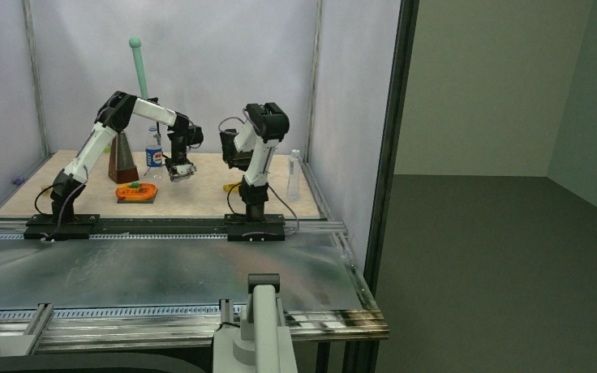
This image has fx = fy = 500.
Input: Work out how far the clear bottle at column 154, row 156 is from the brown metronome at column 133, row 174.
[A] 0.21 m
[B] 0.12 m
[C] 0.07 m
[D] 0.37 m
Output: [B] 0.12 m
Input: Where along the depth axis is point column 348, row 119, counting from the camera?
[A] 1.72 m
[B] 0.90 m
Output: [A] 1.72 m
Input: Quick one: depth of the brown metronome at column 133, row 174?
[A] 1.99 m
[B] 2.99 m
[C] 4.49 m
Output: [A] 1.99 m
Input: Compared with the green rod at column 134, row 45, is point column 87, row 132 closer to the camera?
[A] No
[B] Yes
Output: [A] No
